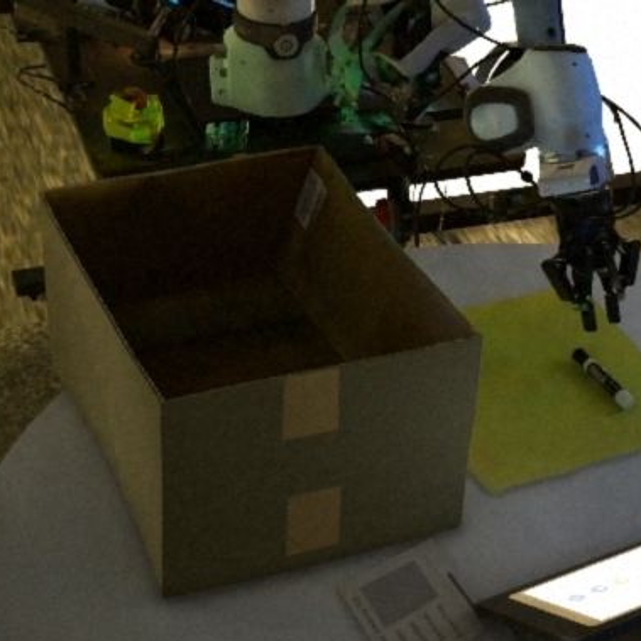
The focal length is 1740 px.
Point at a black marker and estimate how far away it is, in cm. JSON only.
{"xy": [619, 398], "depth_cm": 215.3}
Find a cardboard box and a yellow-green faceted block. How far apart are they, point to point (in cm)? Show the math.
Cardboard box: pixel (281, 381), depth ≈ 175.6 cm
Yellow-green faceted block: pixel (124, 127), depth ≈ 244.6 cm
Difference in the image plane ≈ 42.6 cm
Depth difference = 244.6 - 175.6 = 69.0 cm
Distance = sqrt(difference in the image plane^2 + depth difference^2) = sqrt(42.6^2 + 69.0^2) = 81.1 cm
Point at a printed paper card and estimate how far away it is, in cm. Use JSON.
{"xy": [399, 591], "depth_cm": 187.4}
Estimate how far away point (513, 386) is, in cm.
219.3
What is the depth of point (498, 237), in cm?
390.2
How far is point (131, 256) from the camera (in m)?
2.136
